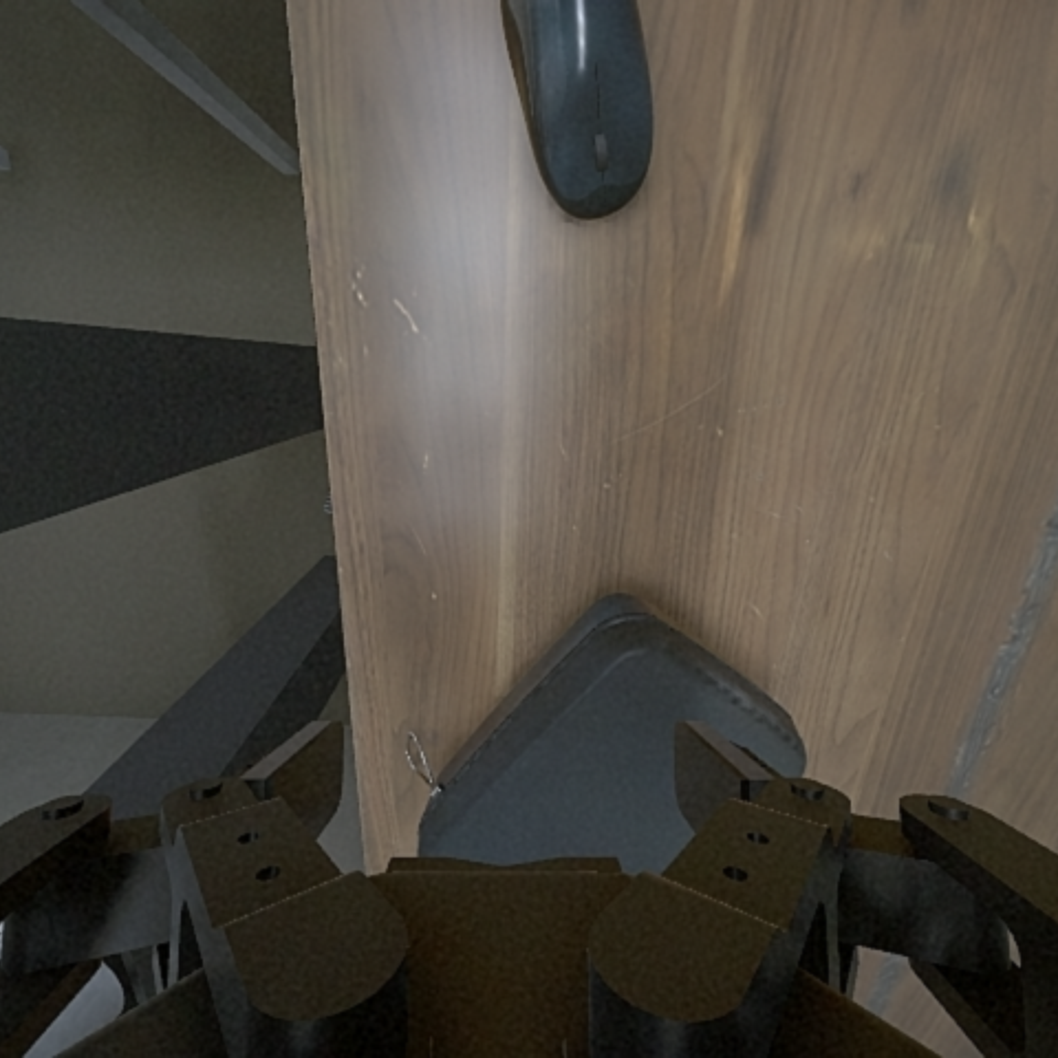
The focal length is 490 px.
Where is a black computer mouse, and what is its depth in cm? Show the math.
Location: (565, 91)
Endpoints: (524, 114), (652, 91)
Apparent size = √((652 - 524)² + (114 - 91)²) = 130 px
Real size ≈ 5.8 cm
Depth = focal length · real size / apparent size = 490 · 5.8 / 130 = 21.9 cm
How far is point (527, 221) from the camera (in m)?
0.26
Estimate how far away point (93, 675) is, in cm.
138.3
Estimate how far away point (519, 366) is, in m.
0.28
